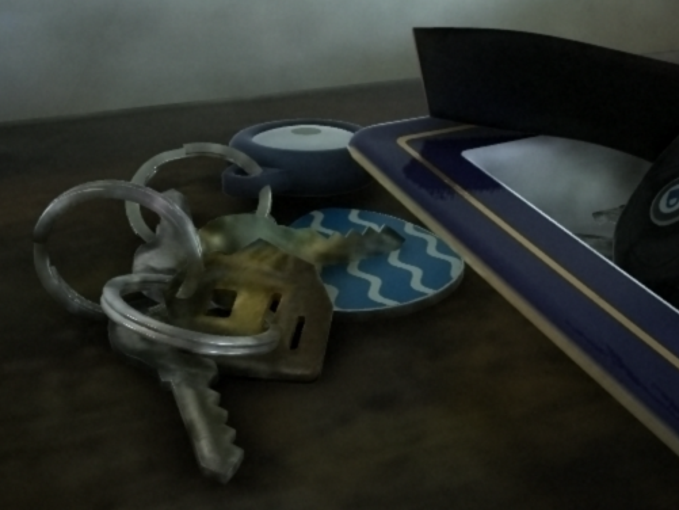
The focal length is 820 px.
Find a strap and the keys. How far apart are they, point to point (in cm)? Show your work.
Strap: at (554, 98), depth: about 16.8 cm
Keys: at (194, 263), depth: about 14.3 cm
Offset across the image: about 7.4 cm
Depth offset = 16.8 - 14.3 = 2.5 cm
Total distance = sqrt(offset across the image^2 + depth offset^2) = sqrt(7.4^2 + 2.5^2) = 7.8 cm
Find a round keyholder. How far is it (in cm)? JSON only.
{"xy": [262, 159], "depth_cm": 18.4}
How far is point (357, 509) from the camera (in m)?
0.113
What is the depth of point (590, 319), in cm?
11.0
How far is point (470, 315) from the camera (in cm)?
15.6
